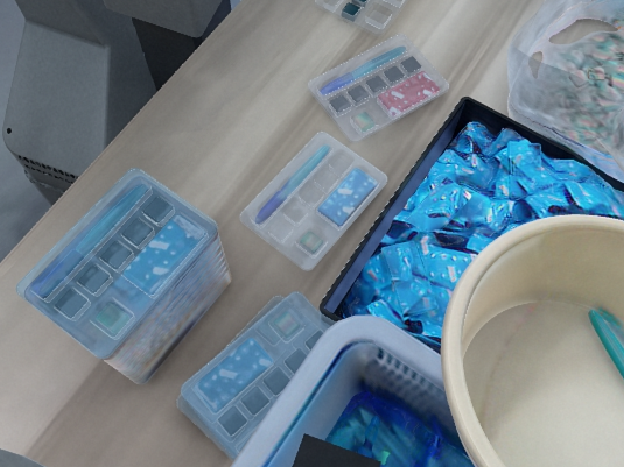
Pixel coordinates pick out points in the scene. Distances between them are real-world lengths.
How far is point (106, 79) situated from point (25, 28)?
0.175 meters

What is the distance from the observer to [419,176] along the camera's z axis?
694 millimetres

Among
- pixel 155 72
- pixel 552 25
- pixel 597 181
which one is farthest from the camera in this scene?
pixel 155 72

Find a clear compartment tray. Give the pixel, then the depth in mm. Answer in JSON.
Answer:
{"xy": [282, 212], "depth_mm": 707}

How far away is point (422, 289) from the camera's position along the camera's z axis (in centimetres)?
58.1

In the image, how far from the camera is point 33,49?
1.129 metres

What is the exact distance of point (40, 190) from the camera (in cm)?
128.6

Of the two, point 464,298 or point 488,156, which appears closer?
point 464,298

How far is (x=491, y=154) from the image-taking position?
2.234 feet

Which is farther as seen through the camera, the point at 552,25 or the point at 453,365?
the point at 552,25

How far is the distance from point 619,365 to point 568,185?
0.621ft

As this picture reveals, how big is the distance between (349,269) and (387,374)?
111 millimetres

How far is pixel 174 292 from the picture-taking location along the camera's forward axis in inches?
22.05

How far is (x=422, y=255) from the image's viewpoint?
1.998 ft

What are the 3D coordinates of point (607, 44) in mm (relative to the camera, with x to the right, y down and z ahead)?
(391, -250, 821)

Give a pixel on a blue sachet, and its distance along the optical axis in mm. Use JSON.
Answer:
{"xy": [392, 261], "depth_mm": 594}

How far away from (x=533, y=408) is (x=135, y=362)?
0.356 m

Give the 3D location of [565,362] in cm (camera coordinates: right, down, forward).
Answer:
(21.9, 11.2, 53.2)

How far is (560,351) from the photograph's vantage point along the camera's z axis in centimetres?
53.7
